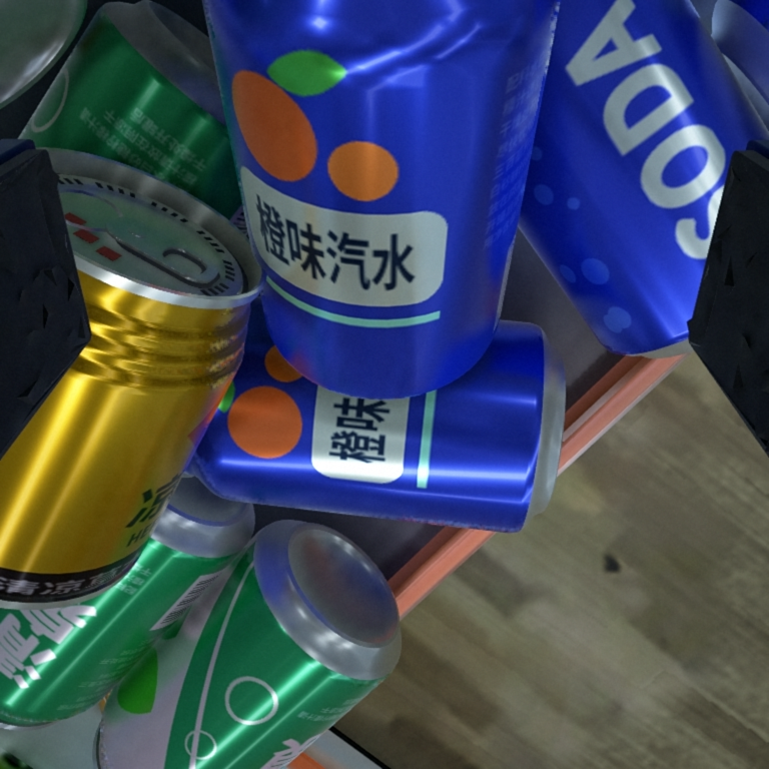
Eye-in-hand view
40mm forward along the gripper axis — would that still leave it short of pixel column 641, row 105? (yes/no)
Yes
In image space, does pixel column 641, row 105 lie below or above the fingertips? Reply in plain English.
Pixel column 641, row 105 appears above the fingertips in the 2D image.
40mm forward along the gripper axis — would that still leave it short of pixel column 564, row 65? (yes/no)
Yes
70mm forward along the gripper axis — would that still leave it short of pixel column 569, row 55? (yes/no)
Yes
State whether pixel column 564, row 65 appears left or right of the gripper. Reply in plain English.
Right, no doubt.
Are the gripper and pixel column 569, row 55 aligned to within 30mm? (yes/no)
No
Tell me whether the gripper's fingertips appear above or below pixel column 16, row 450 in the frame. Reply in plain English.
In the frame, the gripper's fingertips are above pixel column 16, row 450.
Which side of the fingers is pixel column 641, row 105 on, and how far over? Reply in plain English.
My estimate is 57mm right.
